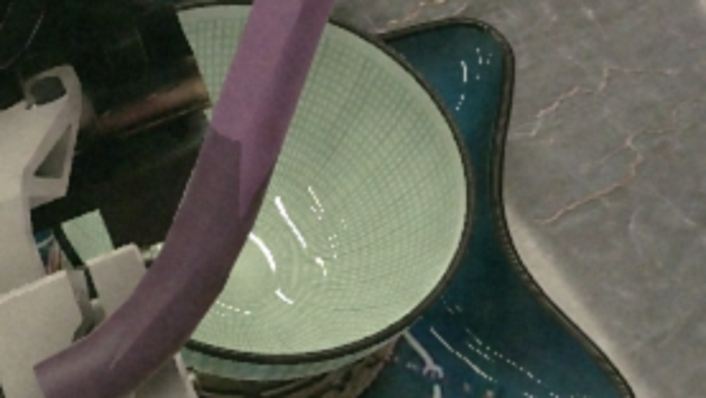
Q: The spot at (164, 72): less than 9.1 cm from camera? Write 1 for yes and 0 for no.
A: 0
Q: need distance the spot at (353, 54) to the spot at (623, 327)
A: 12.2 cm
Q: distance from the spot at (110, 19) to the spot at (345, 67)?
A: 16.9 cm
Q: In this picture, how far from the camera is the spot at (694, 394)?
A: 39.1 cm
